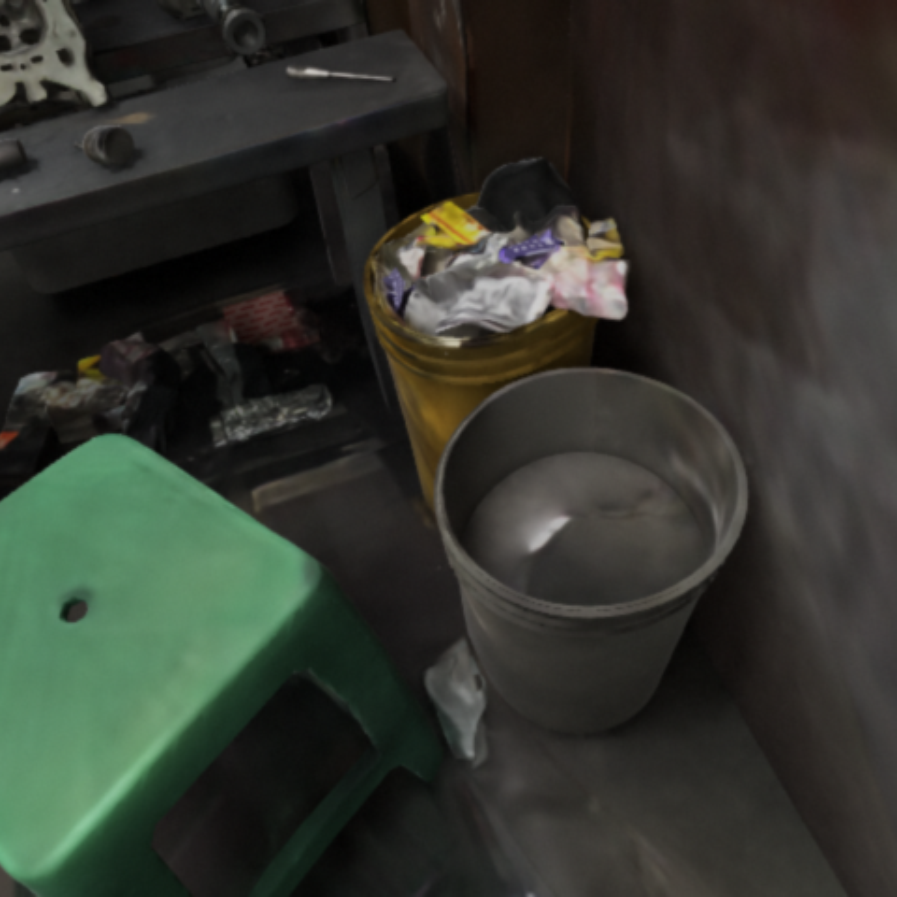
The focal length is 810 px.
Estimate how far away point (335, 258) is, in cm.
140.8
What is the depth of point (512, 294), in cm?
81.1
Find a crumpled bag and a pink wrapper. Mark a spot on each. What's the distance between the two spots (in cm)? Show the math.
Crumpled bag: at (522, 299), depth ≈ 80.9 cm
Pink wrapper: at (604, 290), depth ≈ 80.0 cm
Difference across the image ≈ 8.1 cm
Depth difference = 80.9 − 80.0 = 0.9 cm
Straight-line distance = √(difference across the image² + depth difference²) = √(8.1² + 0.9²) = 8.1 cm
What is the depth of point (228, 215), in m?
1.46
